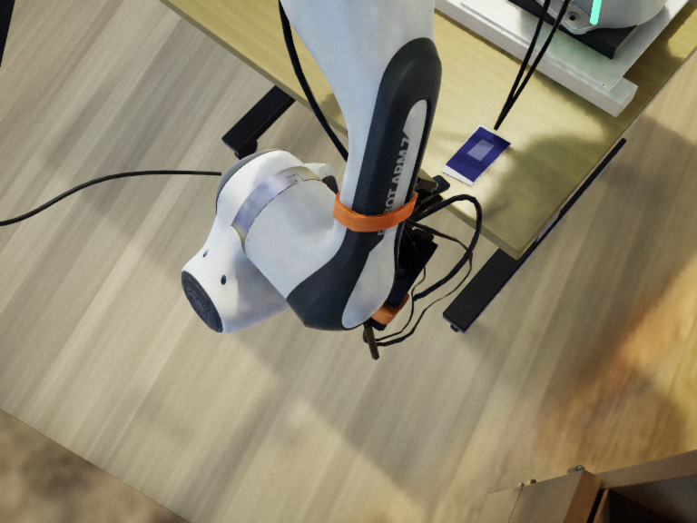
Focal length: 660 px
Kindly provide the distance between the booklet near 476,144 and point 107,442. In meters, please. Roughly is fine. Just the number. 1.3
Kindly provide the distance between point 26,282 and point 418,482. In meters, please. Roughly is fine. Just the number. 1.2
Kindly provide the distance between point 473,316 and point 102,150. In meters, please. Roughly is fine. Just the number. 1.2
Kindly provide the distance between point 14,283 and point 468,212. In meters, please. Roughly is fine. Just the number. 1.5
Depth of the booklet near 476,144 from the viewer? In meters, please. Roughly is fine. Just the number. 0.9
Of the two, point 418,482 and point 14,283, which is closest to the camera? point 418,482
